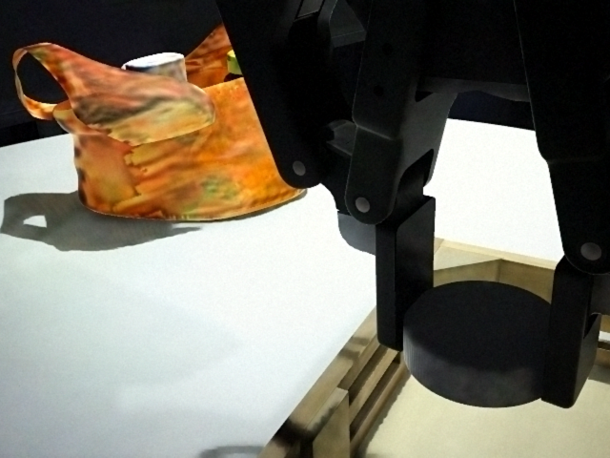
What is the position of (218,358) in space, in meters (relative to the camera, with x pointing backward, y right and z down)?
(-0.363, -0.047, 0.071)

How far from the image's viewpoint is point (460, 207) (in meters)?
0.518

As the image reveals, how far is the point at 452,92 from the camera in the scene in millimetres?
140

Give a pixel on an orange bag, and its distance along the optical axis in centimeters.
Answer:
[179, 137], 49.4 centimeters

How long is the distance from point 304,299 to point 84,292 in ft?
0.475

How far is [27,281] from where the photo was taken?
1.460ft

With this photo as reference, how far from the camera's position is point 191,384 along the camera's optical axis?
345 mm

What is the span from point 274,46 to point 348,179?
1.45 inches

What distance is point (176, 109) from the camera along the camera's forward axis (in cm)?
46.4

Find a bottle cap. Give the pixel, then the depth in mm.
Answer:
[485, 350], 160 mm

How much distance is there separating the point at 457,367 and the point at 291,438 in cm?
9.8

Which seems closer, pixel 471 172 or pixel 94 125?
pixel 94 125

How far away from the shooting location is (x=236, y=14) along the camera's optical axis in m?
0.160

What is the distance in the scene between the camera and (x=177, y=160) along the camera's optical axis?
499mm

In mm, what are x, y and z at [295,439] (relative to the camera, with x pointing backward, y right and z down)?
(-234, -3, 74)

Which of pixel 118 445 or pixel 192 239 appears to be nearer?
pixel 118 445

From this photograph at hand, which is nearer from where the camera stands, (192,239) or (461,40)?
(461,40)

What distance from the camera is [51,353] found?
1.224ft

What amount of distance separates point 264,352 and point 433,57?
0.255 metres
